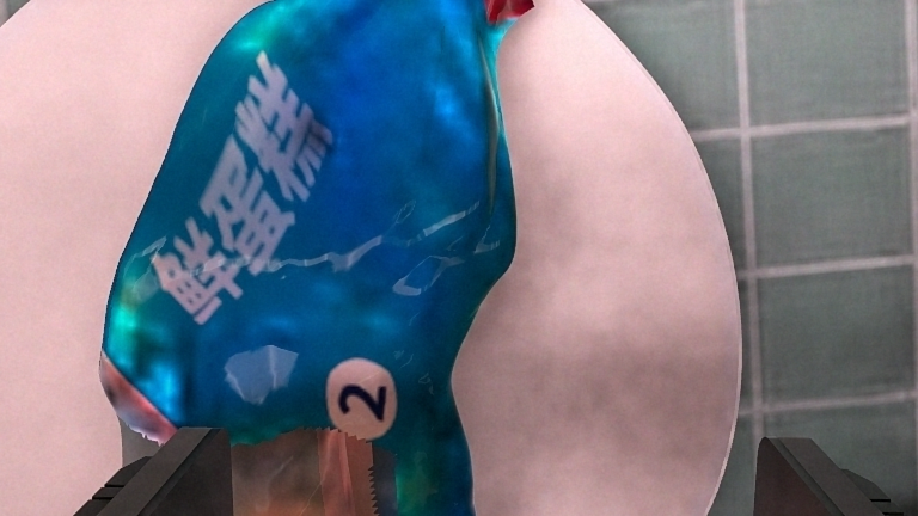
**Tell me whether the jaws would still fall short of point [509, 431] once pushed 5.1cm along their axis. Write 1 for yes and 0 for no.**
1

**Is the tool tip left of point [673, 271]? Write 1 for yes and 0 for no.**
1

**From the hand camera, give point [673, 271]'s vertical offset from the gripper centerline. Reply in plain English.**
Approximately 2.0cm up.

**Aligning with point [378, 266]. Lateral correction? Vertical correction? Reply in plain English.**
Translate 2.3cm left and 2.9cm up.

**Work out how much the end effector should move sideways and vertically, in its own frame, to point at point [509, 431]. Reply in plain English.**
Go 0.5cm right and 2.6cm down.

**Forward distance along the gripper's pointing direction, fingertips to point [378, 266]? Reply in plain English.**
About 3.3cm, forward only.

